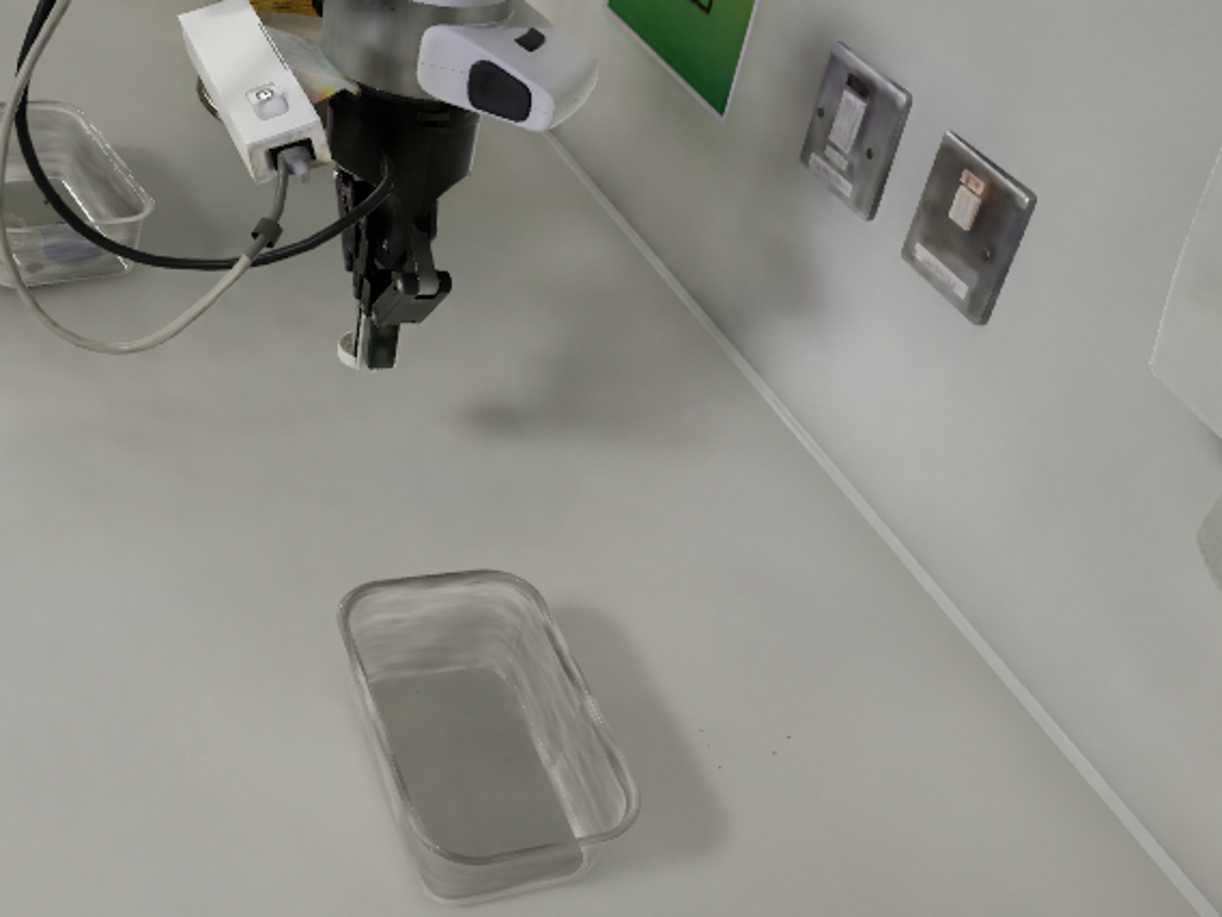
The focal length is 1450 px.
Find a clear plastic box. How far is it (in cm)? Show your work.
Position in the image: (450, 735)
Opposite edges: (372, 765), (590, 688)
Span in the image = √((590 - 372)² + (765 - 688)²) = 231 px
True span ≈ 11.0 cm
Depth = focal length × true span / span in the image = 1450 × 11.0 / 231 = 69.0 cm
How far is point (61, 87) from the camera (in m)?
1.175
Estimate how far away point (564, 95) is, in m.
0.671
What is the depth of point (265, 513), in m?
0.833
